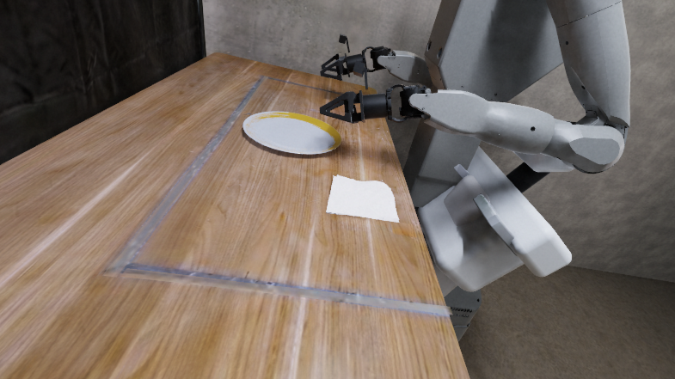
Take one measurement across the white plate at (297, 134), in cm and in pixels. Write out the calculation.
Physical size ≈ 26.0 cm
Edge pixels: (243, 123), (340, 142)
Size in pixels = sqrt((340 - 243)^2 + (142 - 123)^2) = 99 px
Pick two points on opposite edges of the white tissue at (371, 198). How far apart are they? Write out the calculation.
Physical size ≈ 14.3 cm
Edge pixels: (330, 193), (394, 202)
Size in pixels = sqrt((394 - 330)^2 + (202 - 193)^2) = 65 px
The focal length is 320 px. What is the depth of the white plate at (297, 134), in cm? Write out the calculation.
Depth = focal length * physical size / size in pixels = 320 * 26.0 / 99 = 84.0 cm
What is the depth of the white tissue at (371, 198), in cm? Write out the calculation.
Depth = focal length * physical size / size in pixels = 320 * 14.3 / 65 = 70.4 cm
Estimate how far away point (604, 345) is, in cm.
169.5
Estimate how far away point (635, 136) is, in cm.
173.5
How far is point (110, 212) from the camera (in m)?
0.495
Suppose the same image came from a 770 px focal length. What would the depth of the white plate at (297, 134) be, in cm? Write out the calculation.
Depth = focal length * physical size / size in pixels = 770 * 26.0 / 99 = 202.2 cm
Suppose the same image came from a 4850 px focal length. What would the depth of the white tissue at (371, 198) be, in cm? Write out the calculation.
Depth = focal length * physical size / size in pixels = 4850 * 14.3 / 65 = 1067.0 cm
